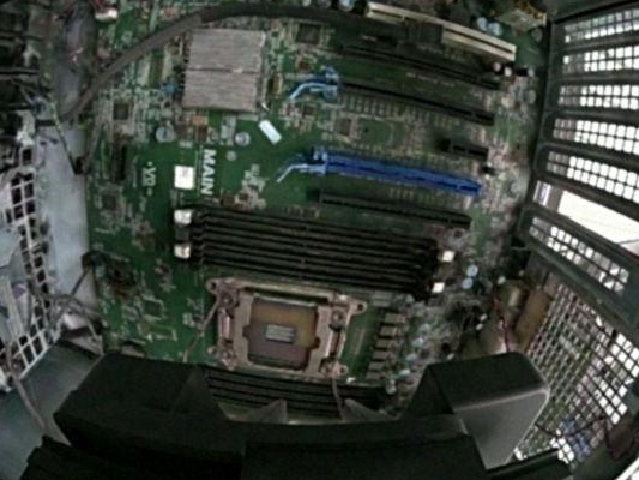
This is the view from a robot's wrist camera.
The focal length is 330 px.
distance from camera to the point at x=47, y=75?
5.6 in
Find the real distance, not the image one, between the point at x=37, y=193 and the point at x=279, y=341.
8.6 in
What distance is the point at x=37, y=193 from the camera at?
7.3 in
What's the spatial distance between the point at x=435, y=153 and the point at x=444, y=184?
0.7 in
